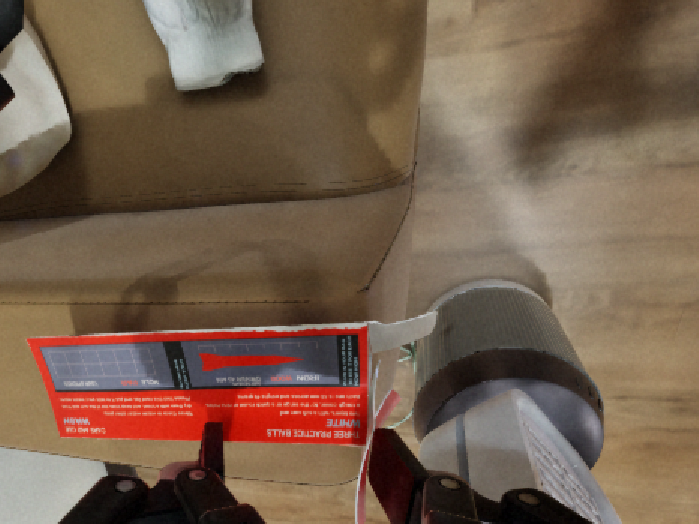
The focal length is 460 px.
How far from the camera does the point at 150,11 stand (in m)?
0.359

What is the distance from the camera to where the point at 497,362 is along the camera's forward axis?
23.63 inches

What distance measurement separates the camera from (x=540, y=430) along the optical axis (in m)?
0.574

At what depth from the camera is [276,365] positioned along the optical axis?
0.152m

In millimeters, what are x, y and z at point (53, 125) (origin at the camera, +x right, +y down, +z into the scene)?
(-259, -114, 391)

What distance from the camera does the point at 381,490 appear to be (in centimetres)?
15.1

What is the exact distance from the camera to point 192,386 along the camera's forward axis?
0.154 metres

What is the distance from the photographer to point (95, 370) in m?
0.153

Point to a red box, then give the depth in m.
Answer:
(272, 403), 0.155 m

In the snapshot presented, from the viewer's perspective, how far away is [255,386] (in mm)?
155

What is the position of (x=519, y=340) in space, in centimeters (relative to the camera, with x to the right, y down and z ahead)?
(19.6, 11.3, 65.0)
